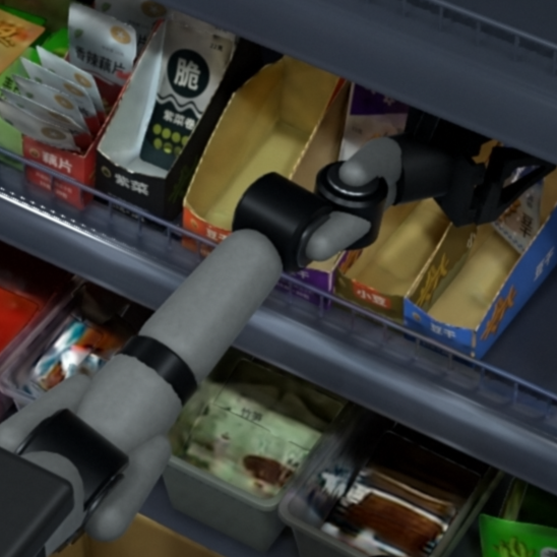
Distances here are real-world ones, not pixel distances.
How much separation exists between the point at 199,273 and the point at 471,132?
10.64 inches

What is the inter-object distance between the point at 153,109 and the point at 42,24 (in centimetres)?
18.0

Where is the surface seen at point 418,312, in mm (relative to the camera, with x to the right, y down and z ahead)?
(117, 28, 1964)

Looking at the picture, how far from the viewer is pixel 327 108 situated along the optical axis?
6.758 feet

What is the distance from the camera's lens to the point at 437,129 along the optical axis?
6.252 feet

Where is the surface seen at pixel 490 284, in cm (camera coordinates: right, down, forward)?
(18.4, 0.5, 204.0)

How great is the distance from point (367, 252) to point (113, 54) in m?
0.287

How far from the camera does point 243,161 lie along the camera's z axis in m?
2.137

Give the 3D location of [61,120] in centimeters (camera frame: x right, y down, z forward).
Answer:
(-18.7, -13.6, 202.3)

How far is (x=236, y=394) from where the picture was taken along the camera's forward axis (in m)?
2.350

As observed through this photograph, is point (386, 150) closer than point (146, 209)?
Yes

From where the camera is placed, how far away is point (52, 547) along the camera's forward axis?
158.6 cm

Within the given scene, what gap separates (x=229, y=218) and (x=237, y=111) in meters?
0.096

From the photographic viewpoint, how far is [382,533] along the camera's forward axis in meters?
2.273

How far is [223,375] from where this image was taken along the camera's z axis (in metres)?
2.355

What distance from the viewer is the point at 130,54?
2.073 metres

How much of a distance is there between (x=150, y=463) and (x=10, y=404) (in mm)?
730

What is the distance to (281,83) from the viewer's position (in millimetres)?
2145

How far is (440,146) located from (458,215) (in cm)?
5.9
